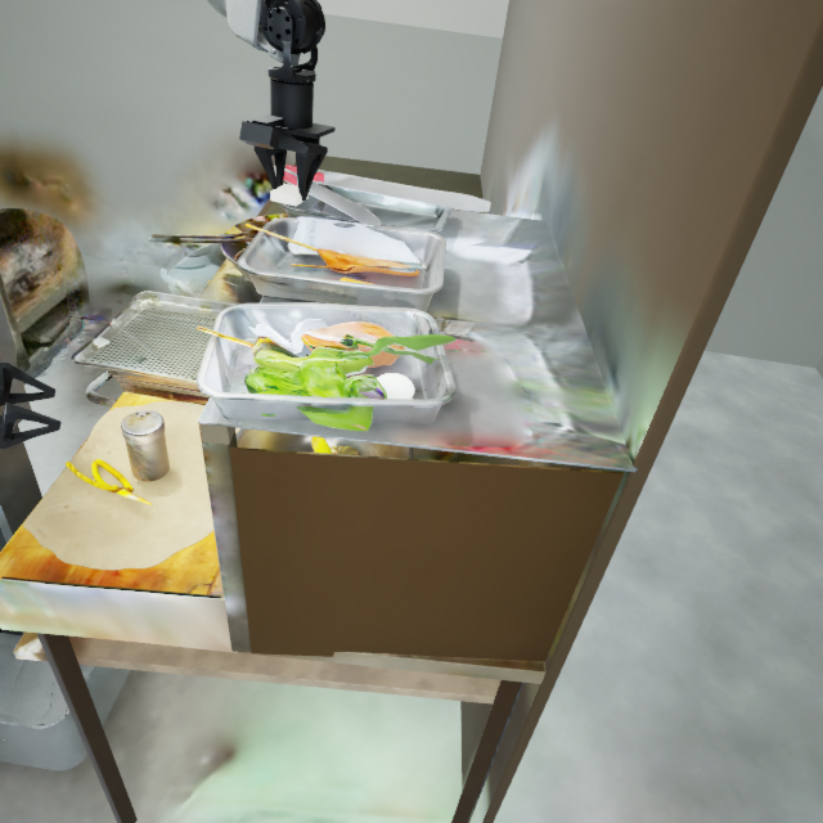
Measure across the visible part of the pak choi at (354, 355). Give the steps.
Physical size: about 4.3 cm
Opposite edges: (354, 336), (354, 374)
Apparent size = 374 - 336 = 38 px
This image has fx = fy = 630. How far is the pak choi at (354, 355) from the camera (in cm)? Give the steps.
Distance = focal length * physical size / apparent size = 630 * 4.3 / 38 = 71.3 cm
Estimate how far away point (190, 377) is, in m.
1.270
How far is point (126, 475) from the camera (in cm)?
109.0
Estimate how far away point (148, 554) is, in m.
0.964
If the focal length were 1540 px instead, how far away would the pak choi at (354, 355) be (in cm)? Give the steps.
Distance = focal length * physical size / apparent size = 1540 * 4.3 / 38 = 174.3 cm
